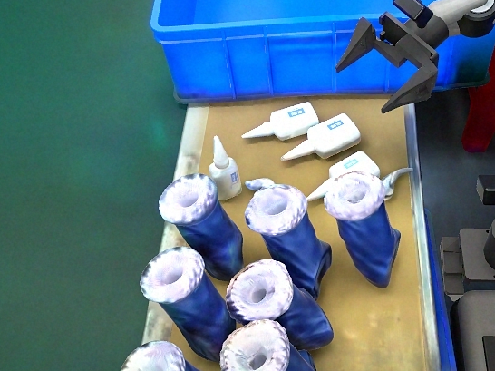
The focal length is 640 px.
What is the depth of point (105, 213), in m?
1.088
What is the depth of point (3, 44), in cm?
138.7
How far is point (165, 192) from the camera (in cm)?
91.0
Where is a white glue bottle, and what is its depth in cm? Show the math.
Position in the image: (334, 140)
Edges: (313, 145), (355, 126)
Span in the image = √((355 - 313)² + (145 - 126)²) = 46 px
True span ≈ 8.0 cm
Distance from the camera = focal length · true span / span in the image = 640 · 8.0 / 46 = 111.3 cm
